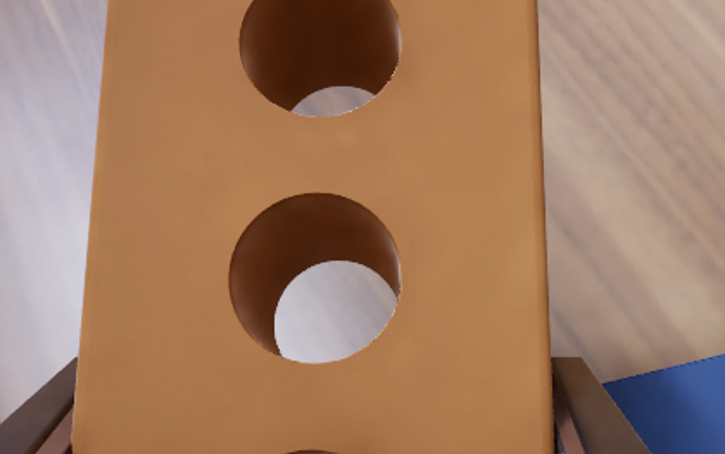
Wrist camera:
Question: Which has the larger distance to the camera, the spot at pixel (12,31) or the brown block seen at (416,152)?
Answer: The spot at pixel (12,31).

Question: What's the depth to the spot at pixel (610,208)? Say it as you would aloud.
Answer: Two hundred forty-seven millimetres.

Question: Which is nearer to us in this shot, the spot at pixel (201,121) or the spot at pixel (382,313)?
Answer: The spot at pixel (201,121).

Question: Measure how far the brown block seen at (416,152) and the spot at pixel (201,121) are from each other. Say it as you would aloud.
Answer: Twenty-six millimetres.

Question: I'd like the distance from the camera to the spot at pixel (14,109). Say it as you would aloud.
Answer: Two hundred seventy-seven millimetres.

